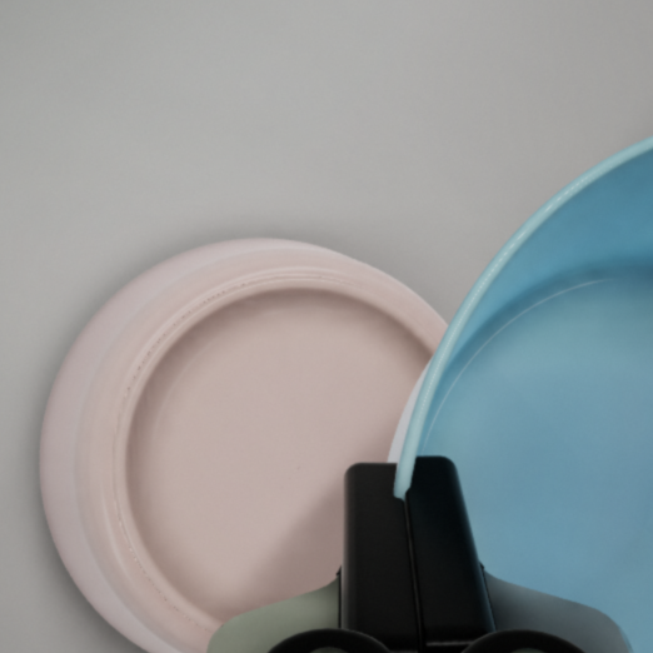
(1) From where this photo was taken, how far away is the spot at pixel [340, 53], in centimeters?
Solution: That's 26.8 cm.
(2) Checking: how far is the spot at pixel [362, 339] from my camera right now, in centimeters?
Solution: Depth: 21.2 cm.
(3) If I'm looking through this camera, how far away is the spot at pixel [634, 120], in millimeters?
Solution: Roughly 289 mm from the viewpoint.
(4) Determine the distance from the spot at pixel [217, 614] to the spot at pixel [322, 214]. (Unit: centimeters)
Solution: 11.6 cm
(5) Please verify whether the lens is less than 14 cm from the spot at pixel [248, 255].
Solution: Nope.
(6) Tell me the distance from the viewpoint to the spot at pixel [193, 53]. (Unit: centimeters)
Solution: The depth is 25.8 cm.
